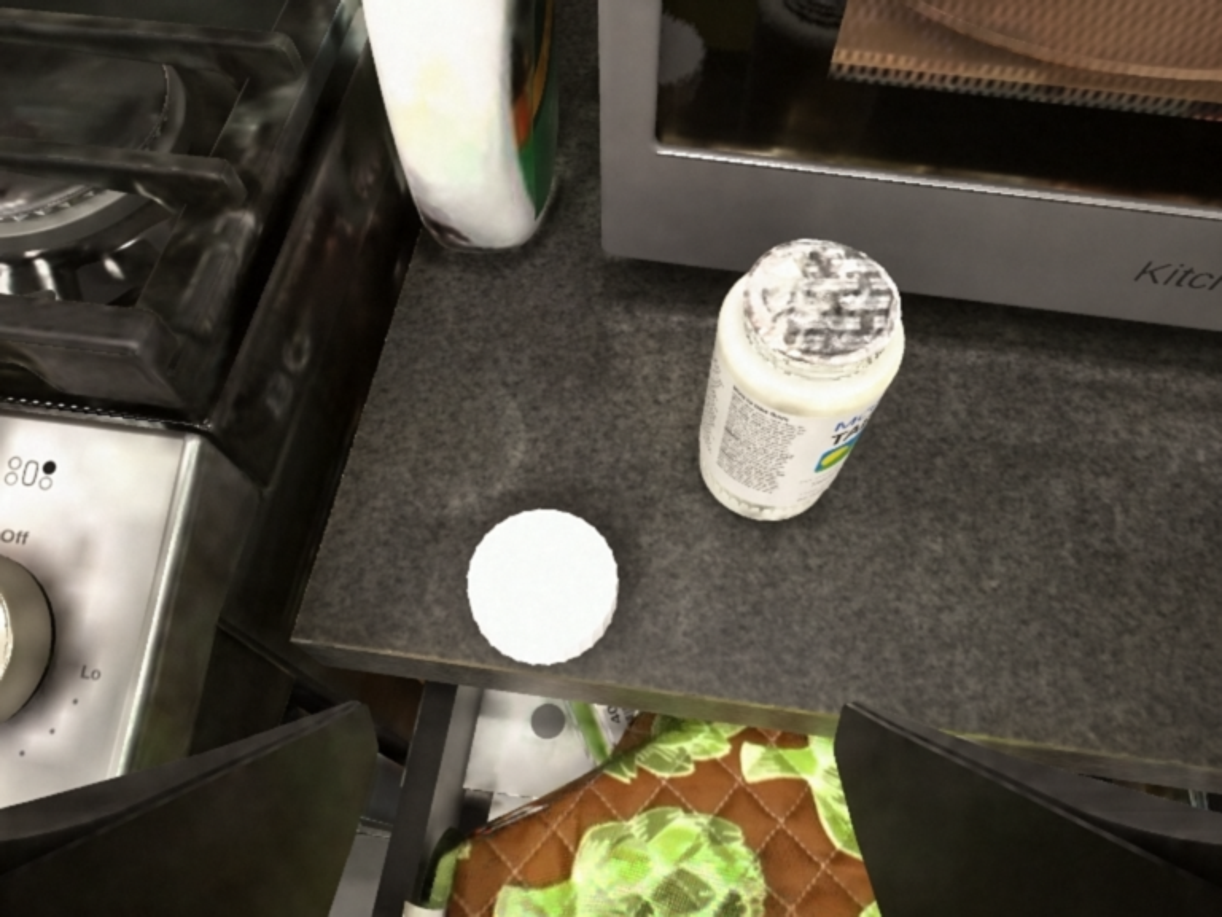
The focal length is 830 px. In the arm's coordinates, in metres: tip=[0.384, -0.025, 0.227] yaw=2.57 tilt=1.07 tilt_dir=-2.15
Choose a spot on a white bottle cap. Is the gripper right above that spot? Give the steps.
White bottle cap: at (543, 596)
Spot straight below the gripper: (610, 817)
Gap right in the image ≈ -0.022 m
Gap up in the image ≈ 0.062 m
Image right, in the arm's axes = (cos(yaw), sin(yaw)) = (cos(2.57), sin(2.57)) = (-0.841, 0.541)
Image up, in the arm's axes = (-sin(yaw), cos(yaw)) = (-0.541, -0.841)
Move = gap right · image right + gap up · image up = -0.022 · (-0.841, 0.541) + 0.062 · (-0.541, -0.841) = (-0.015, -0.064) m
Target = tip + move = (0.384, -0.025) + (-0.015, -0.064) = (0.369, -0.089) m
Distance to move = √((-0.015)² + (-0.064)²) = 0.066 m
Lined up (within 0.02 m)? 0.066 ≥ 0.02, so no
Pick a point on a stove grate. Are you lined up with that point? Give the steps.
Stove grate: at (96, 349)
Spot straight below the gripper: (610, 817)
Gap right in the image ≈ -0.137 m
Gap up in the image ≈ 0.106 m
Image right, in the arm's axes = (cos(yaw), sin(yaw)) = (cos(2.57), sin(2.57)) = (-0.841, 0.541)
Image up, in the arm's axes = (-sin(yaw), cos(yaw)) = (-0.541, -0.841)
Move = gap right · image right + gap up · image up = -0.137 · (-0.841, 0.541) + 0.106 · (-0.541, -0.841) = (0.058, -0.163) m
Target = tip + move = (0.384, -0.025) + (0.058, -0.163) = (0.442, -0.188) m
Distance to move = √(0.058² + (-0.163)²) = 0.173 m
Lined up (within 0.02 m)? 0.173 ≥ 0.02, so no
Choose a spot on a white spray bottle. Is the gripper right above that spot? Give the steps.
White spray bottle: at (457, 144)
Spot straight below the gripper: (610, 817)
Gap right in the image ≈ -0.054 m
Gap up in the image ≈ 0.213 m
Image right, in the arm's axes = (cos(yaw), sin(yaw)) = (cos(2.57), sin(2.57)) = (-0.841, 0.541)
Image up, in the arm's axes = (-sin(yaw), cos(yaw)) = (-0.541, -0.841)
Move = gap right · image right + gap up · image up = -0.054 · (-0.841, 0.541) + 0.213 · (-0.541, -0.841) = (-0.070, -0.208) m
Target = tip + move = (0.384, -0.025) + (-0.070, -0.208) = (0.314, -0.233) m
Distance to move = √((-0.070)² + (-0.208)²) = 0.219 m
Lined up (within 0.02 m)? 0.219 ≥ 0.02, so no
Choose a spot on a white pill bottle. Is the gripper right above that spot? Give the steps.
White pill bottle: at (804, 347)
Spot straight below the gripper: (610, 817)
Gap right in the image ≈ 0.052 m
Gap up in the image ≈ 0.102 m
Image right, in the arm's axes = (cos(yaw), sin(yaw)) = (cos(2.57), sin(2.57)) = (-0.841, 0.541)
Image up, in the arm's axes = (-sin(yaw), cos(yaw)) = (-0.541, -0.841)
Move = gap right · image right + gap up · image up = 0.052 · (-0.841, 0.541) + 0.102 · (-0.541, -0.841) = (-0.099, -0.058) m
Target = tip + move = (0.384, -0.025) + (-0.099, -0.058) = (0.285, -0.083) m
Distance to move = √((-0.099)² + (-0.058)²) = 0.115 m
Lined up (within 0.02 m)? 0.115 ≥ 0.02, so no
